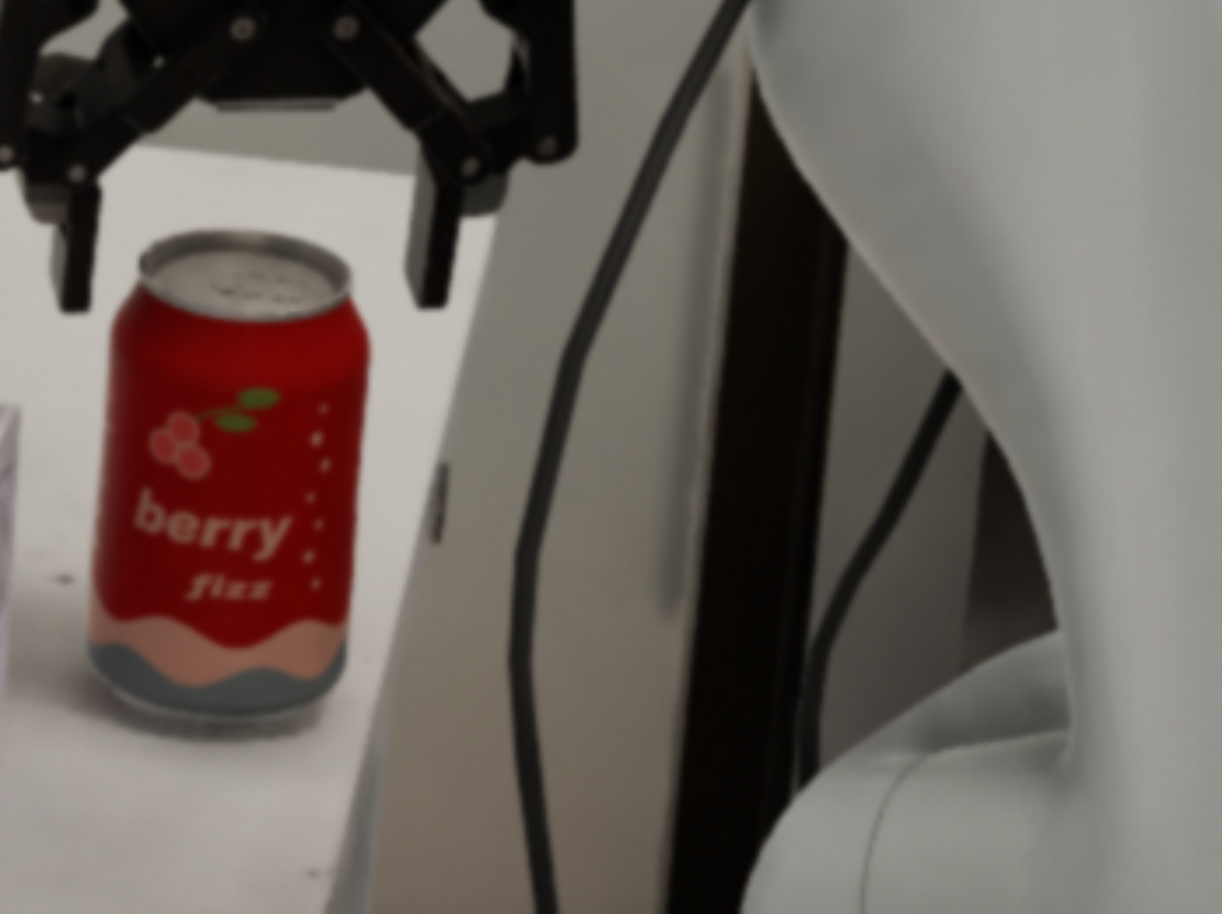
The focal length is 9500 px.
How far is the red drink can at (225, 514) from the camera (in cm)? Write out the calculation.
True span ≈ 12.6 cm
Endpoints: (208, 727), (249, 231)
Apparent span = √((249 - 208)² + (727 - 231)²) = 498 px
Depth = focal length · true span / apparent span = 9500 · 12.6 / 498 = 240.4 cm
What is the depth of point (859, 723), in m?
3.217
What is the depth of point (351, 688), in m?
2.433
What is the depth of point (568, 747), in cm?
324.9
